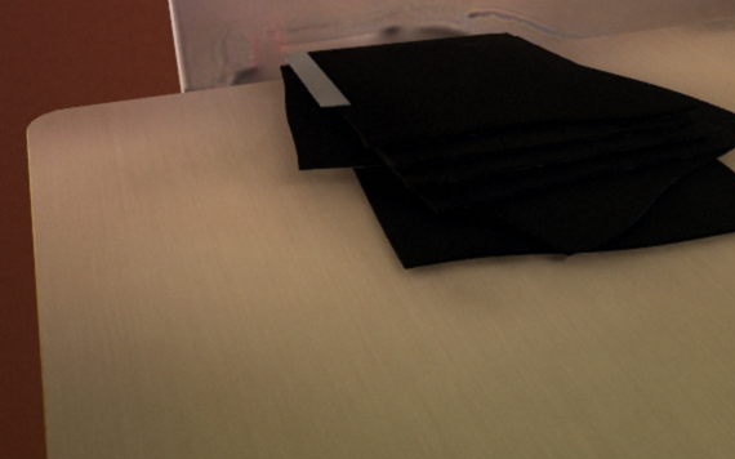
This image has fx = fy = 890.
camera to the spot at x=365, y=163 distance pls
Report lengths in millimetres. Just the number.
705
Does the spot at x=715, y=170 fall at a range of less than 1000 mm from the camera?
Yes.
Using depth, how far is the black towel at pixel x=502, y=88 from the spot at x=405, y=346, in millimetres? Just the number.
290
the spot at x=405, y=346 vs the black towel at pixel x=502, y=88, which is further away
black towel at pixel x=502, y=88
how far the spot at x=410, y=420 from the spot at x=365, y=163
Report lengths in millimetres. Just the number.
255
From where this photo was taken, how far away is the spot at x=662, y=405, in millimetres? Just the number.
522
